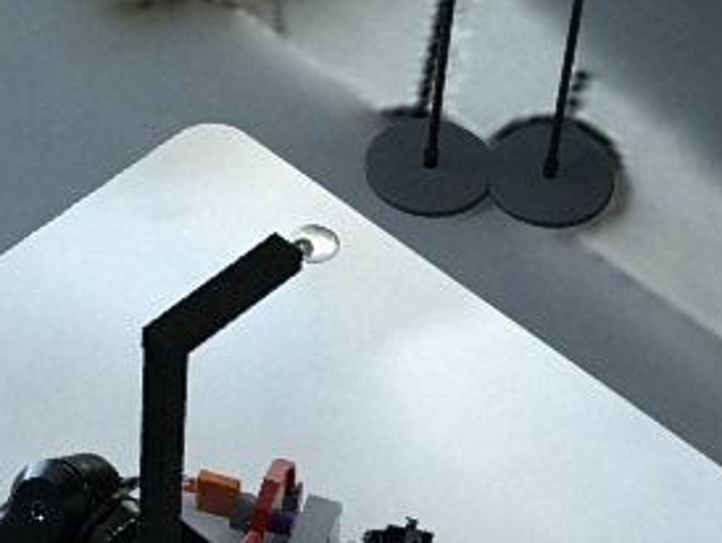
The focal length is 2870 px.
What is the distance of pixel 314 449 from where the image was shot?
351.7 cm

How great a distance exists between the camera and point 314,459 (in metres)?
3.506

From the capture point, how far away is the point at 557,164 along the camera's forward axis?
4.854 m

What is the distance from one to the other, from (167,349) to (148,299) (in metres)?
1.160

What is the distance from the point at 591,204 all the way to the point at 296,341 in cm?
130.9

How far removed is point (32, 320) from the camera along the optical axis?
3627mm

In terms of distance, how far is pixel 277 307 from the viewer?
367.0cm

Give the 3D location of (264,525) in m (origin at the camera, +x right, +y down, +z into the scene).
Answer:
(-0.108, 0.285, 3.210)

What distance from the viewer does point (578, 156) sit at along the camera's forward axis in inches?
193.43

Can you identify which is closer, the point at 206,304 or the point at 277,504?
the point at 206,304

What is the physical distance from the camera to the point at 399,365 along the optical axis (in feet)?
11.872

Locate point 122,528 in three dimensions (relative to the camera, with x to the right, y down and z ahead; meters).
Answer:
(-0.232, 0.250, 2.793)

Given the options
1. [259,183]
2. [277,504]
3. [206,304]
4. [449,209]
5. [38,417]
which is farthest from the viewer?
[449,209]

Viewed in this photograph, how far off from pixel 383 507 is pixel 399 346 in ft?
0.850

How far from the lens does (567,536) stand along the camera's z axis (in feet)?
11.330

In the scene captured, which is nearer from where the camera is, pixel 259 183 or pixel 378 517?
pixel 378 517

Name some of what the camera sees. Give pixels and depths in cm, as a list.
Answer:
- orange block handle [209,499]: 327.3 cm

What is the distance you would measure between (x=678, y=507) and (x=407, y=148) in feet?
4.985
